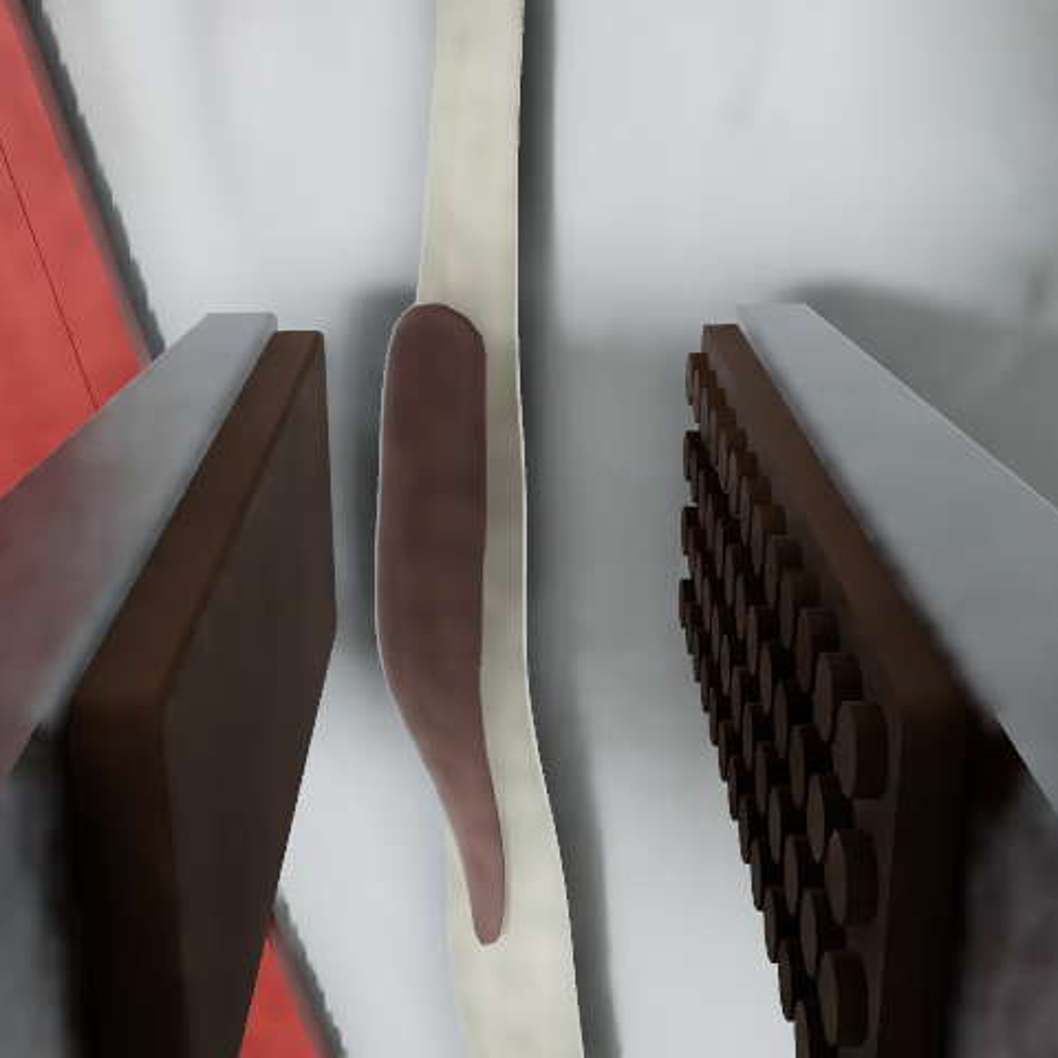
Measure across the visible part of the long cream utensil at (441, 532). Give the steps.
Physical size ≈ 1.1 cm
Opposite edges: (377, 536), (526, 528)
Size in the image = sqrt((526 - 377)^2 + (536 - 528)^2) = 149 px
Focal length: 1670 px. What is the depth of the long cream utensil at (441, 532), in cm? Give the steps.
Depth = focal length * physical size / size in the image = 1670 * 1.1 / 149 = 12.3 cm
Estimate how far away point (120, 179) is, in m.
0.121
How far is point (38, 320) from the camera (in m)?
0.120
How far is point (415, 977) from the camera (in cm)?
14.2
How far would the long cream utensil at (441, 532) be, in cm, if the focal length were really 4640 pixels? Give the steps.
Depth = focal length * physical size / size in the image = 4640 * 1.1 / 149 = 34.3 cm
